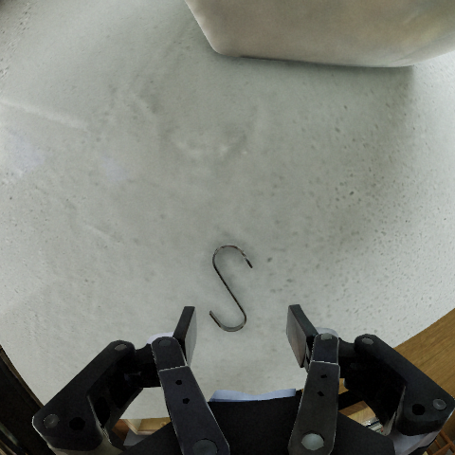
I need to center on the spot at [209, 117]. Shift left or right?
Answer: left
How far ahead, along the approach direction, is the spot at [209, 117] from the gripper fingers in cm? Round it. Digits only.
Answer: 4
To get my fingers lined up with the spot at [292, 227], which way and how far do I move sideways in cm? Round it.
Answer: right: 4
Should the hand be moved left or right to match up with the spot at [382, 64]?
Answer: right
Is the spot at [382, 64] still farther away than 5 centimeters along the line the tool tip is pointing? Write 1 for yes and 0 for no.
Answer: 0
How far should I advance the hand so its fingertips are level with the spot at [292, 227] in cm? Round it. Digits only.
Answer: 4
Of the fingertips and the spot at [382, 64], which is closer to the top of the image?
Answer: the spot at [382, 64]
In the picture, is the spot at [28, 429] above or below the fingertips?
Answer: below
